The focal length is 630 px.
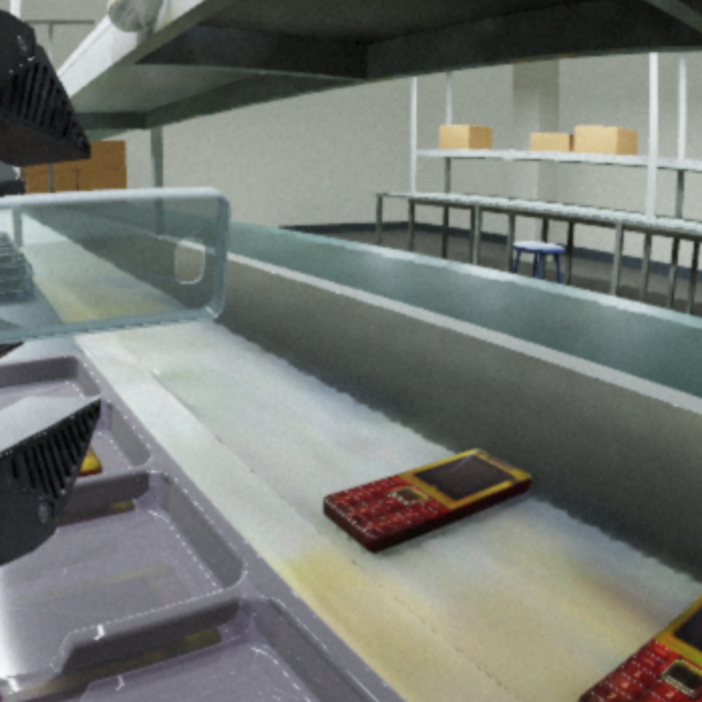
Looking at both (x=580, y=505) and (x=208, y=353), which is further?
(x=208, y=353)

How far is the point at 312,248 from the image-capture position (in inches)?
63.23

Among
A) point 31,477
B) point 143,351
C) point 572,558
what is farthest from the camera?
point 143,351

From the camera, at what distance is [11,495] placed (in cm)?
12.9

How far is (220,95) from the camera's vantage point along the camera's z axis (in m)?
1.294

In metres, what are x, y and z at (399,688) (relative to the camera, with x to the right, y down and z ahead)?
(0.022, 0.141, 0.237)

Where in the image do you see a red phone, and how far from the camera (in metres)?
(664, 698), 0.206 metres

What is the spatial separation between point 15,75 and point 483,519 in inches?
13.36

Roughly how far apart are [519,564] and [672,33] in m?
0.480

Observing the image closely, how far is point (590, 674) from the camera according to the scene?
240 mm

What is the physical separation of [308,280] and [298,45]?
1.495 ft

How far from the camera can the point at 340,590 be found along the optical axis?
0.303 meters

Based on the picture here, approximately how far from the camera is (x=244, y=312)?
2.896 feet

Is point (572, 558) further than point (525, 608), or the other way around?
point (572, 558)

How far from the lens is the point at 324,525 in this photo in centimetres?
36.2

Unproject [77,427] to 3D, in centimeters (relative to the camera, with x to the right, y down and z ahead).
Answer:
(-8.0, 2.3, 17.2)

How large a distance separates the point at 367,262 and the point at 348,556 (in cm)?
109.8

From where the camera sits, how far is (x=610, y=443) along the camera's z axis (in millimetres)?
478
